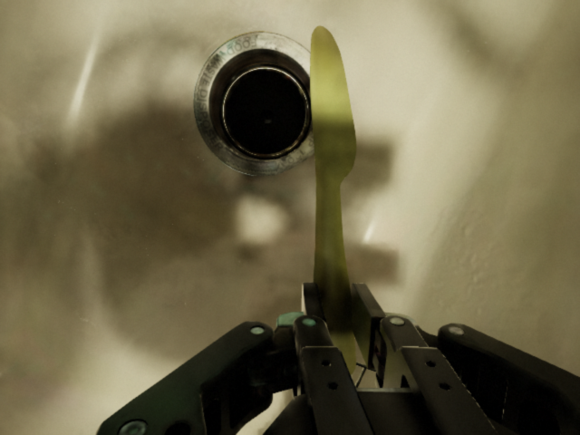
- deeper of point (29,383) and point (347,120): point (29,383)
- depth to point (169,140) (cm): 28.3
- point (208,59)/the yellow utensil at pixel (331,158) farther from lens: point (208,59)
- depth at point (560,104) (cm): 19.6
